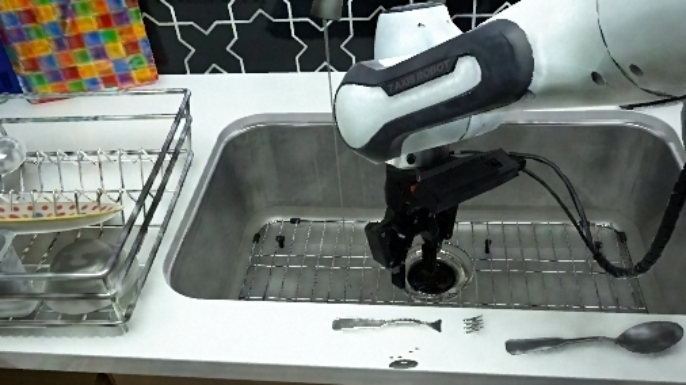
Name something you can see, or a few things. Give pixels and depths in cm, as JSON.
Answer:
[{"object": "silver spoon", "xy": [635, 335], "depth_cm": 71.4}, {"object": "sink grid", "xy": [255, 240], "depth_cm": 119.5}, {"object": "metal dish rack", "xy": [11, 323], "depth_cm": 76.6}, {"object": "fork", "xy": [357, 321], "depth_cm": 75.6}]

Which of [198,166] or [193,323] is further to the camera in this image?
[198,166]

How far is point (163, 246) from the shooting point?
2.913 ft

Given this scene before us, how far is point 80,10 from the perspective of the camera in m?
1.133

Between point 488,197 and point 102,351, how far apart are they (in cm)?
71.2

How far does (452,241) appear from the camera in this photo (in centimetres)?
119.3

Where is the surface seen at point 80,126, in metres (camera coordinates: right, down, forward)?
(-0.461, -0.116, 1.138)

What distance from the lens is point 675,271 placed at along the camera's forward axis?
0.958 m

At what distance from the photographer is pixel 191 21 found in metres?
1.177

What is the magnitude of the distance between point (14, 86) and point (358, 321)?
2.867 feet

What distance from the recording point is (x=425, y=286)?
1.142 m

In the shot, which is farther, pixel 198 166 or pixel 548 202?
pixel 548 202

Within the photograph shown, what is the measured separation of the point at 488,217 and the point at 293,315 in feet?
1.795

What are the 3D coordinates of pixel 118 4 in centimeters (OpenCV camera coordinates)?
(-39.5, -33.1, 114.0)

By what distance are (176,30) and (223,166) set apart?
11.44 inches

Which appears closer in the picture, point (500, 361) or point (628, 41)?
point (628, 41)

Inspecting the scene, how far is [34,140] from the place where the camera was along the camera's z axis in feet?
3.662

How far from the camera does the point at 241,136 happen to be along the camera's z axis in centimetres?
113.2
